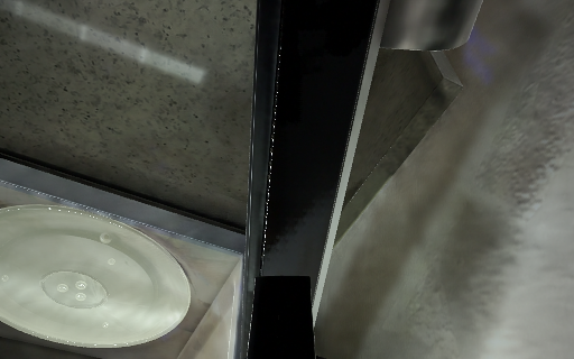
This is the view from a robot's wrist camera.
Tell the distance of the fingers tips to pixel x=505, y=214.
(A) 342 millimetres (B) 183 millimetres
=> B
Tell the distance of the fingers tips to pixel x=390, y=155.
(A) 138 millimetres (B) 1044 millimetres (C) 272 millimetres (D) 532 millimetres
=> C
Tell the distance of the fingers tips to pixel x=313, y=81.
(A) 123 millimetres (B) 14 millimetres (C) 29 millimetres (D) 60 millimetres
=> D
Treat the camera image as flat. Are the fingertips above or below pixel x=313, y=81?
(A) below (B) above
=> A
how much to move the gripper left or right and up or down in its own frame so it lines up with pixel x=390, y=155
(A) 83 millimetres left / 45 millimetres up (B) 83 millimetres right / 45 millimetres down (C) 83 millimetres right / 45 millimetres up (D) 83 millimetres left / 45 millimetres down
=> B
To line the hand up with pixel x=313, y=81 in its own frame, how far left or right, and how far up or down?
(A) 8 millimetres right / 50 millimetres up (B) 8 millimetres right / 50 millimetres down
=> A
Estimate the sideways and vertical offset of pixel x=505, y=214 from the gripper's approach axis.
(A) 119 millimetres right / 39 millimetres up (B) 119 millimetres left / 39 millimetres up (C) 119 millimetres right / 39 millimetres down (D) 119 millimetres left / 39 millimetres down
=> C
